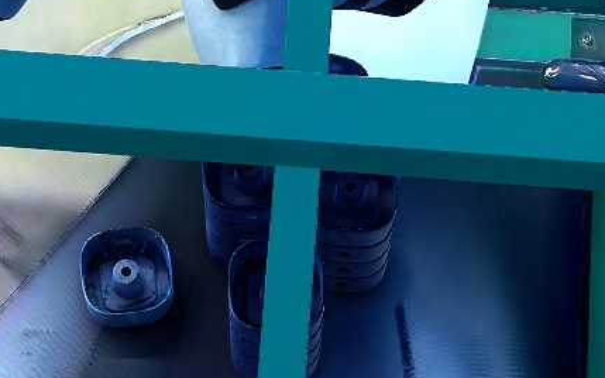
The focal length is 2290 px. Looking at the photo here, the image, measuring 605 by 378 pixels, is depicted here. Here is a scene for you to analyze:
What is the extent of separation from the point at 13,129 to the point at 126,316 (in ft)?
2.734

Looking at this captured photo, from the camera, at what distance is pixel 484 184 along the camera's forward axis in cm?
213.0

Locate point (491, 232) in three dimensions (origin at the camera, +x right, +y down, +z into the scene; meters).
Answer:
(0.174, 0.040, 2.114)

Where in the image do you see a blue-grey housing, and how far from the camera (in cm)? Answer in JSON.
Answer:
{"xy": [129, 301], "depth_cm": 207.7}

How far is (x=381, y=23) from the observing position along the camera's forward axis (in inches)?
85.62

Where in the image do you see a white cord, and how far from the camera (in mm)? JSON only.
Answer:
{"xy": [171, 17], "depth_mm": 2161}

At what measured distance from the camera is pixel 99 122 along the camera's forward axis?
1208 millimetres

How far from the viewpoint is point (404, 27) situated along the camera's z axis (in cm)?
217.4

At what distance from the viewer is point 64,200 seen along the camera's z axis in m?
2.113

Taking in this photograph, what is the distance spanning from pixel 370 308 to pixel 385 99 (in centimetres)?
88.4

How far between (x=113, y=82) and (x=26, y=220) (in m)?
0.906

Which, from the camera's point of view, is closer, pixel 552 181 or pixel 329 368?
pixel 552 181

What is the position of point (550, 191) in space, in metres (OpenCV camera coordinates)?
(0.230, 0.002, 2.129)

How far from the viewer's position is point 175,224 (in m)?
2.110

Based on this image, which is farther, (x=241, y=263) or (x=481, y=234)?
(x=481, y=234)

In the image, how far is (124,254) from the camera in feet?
6.881

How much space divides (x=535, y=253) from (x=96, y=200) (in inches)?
16.01

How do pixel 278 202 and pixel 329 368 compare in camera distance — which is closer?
pixel 278 202

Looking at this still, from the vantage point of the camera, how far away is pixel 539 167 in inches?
47.91
